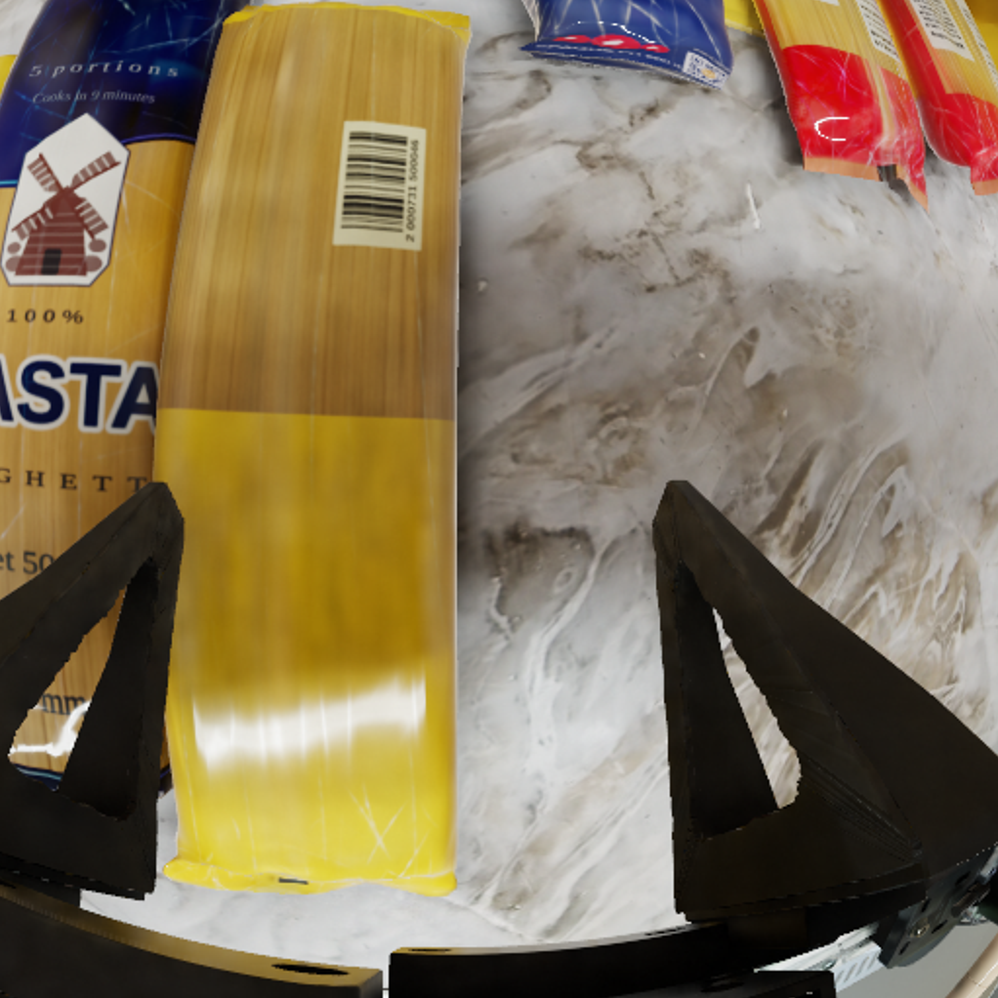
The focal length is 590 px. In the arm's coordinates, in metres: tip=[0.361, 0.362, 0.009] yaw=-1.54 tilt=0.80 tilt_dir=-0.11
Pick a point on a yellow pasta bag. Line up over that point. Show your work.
Yellow pasta bag: pixel (342, 100)
Going straight down, the gripper lands at: (398, 490)
Error right in the picture ≈ -0.018 m
Error up in the picture ≈ 0.108 m
Picture right, in the arm's axes = (cos(yaw), sin(yaw)) = (cos(-1.54), sin(-1.54)) = (0.031, -1.000)
Picture up, in the arm's axes = (-sin(yaw), cos(yaw)) = (1.000, 0.031)
Move = error right · picture right + error up · picture up = -0.018 · (0.031, -1.000) + 0.108 · (1.000, 0.031) = (0.107, 0.021) m
New position = tip + move = (0.361, 0.362) + (0.107, 0.021) = (0.468, 0.383) m
Length of the move = √(0.107² + 0.021²) = 0.109 m
Already lined up (within 0.02 m)? 0.109 ≥ 0.02, so no
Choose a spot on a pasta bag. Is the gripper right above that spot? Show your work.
Pasta bag: pixel (110, 174)
Going straight down, the gripper lands at: (398, 490)
Error right in the picture ≈ -0.081 m
Error up in the picture ≈ 0.085 m
Picture right, in the arm's axes = (cos(yaw), sin(yaw)) = (cos(-1.54), sin(-1.54)) = (0.031, -1.000)
Picture up, in the arm's axes = (-sin(yaw), cos(yaw)) = (1.000, 0.031)
Move = error right · picture right + error up · picture up = -0.081 · (0.031, -1.000) + 0.085 · (1.000, 0.031) = (0.082, 0.084) m
New position = tip + move = (0.361, 0.362) + (0.082, 0.084) = (0.443, 0.446) m
Length of the move = √(0.082² + 0.084²) = 0.117 m
Lined up (within 0.02 m)? 0.117 ≥ 0.02, so no
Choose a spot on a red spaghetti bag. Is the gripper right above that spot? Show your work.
Red spaghetti bag: pixel (823, 88)
Going straight down, the gripper lands at: (398, 490)
Error right in the picture ≈ 0.156 m
Error up in the picture ≈ 0.144 m
Picture right, in the arm's axes = (cos(yaw), sin(yaw)) = (cos(-1.54), sin(-1.54)) = (0.031, -1.000)
Picture up, in the arm's axes = (-sin(yaw), cos(yaw)) = (1.000, 0.031)
Move = error right · picture right + error up · picture up = 0.156 · (0.031, -1.000) + 0.144 · (1.000, 0.031) = (0.149, -0.152) m
New position = tip + move = (0.361, 0.362) + (0.149, -0.152) = (0.510, 0.210) m
Length of the move = √(0.149² + (-0.152)²) = 0.213 m
Lined up (within 0.02 m)? 0.213 ≥ 0.02, so no
